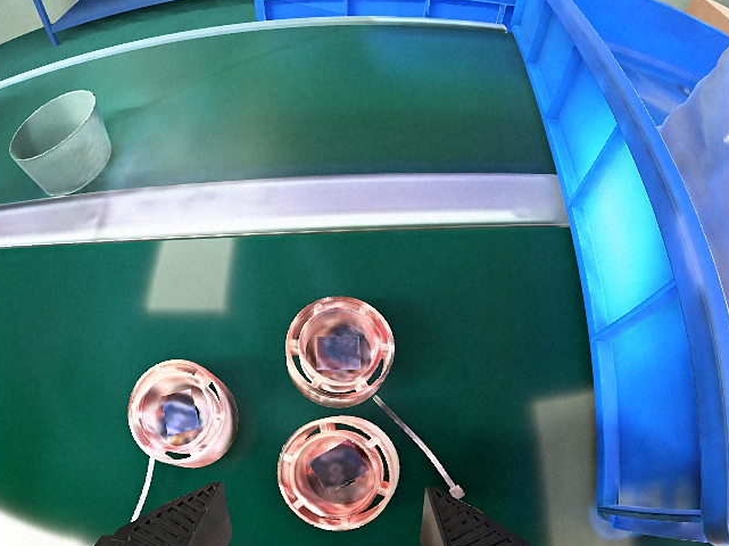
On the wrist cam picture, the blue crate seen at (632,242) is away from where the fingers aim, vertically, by 10.0cm up.
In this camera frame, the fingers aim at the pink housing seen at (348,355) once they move up.
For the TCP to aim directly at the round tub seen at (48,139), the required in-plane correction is 29.0cm to the left and 20.3cm up.
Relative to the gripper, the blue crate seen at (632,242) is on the right.
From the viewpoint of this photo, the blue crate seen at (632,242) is 19.7cm away.
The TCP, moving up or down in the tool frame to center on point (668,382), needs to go 3.3cm up.
